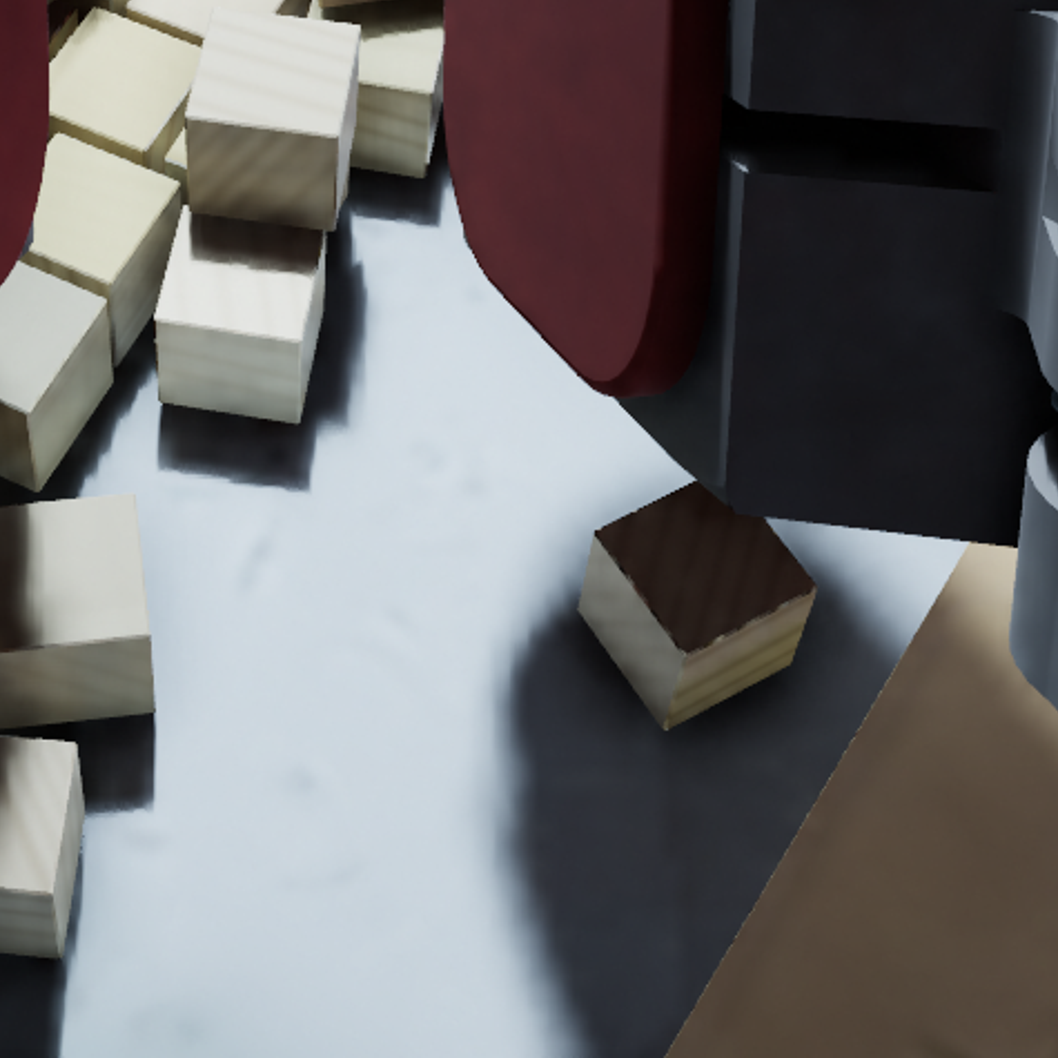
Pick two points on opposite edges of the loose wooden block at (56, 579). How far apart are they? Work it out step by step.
Physical span ~ 1.4 cm
Opposite edges: (48, 501), (71, 721)
Apparent span = sqrt((71 - 48)**2 + (721 - 501)**2) = 221 px
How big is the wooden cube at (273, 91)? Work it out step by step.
Physical span ~ 1.4 cm
Opposite edges: (257, 220), (284, 15)
Apparent span = sqrt((284 - 257)**2 + (220 - 15)**2) = 207 px
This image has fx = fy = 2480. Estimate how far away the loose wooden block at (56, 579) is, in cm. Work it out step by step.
Depth = focal length * physical span / apparent span = 2480 * 1.4 / 221 = 15.7 cm
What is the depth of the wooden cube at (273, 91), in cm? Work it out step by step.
Depth = focal length * physical span / apparent span = 2480 * 1.4 / 207 = 16.8 cm
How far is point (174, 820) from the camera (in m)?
0.152
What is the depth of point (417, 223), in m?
0.180
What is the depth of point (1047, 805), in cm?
14.3
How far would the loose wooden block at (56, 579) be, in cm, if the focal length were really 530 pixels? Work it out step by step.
Depth = focal length * physical span / apparent span = 530 * 1.4 / 221 = 3.4 cm
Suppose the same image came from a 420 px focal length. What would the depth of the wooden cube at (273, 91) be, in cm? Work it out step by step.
Depth = focal length * physical span / apparent span = 420 * 1.4 / 207 = 2.8 cm
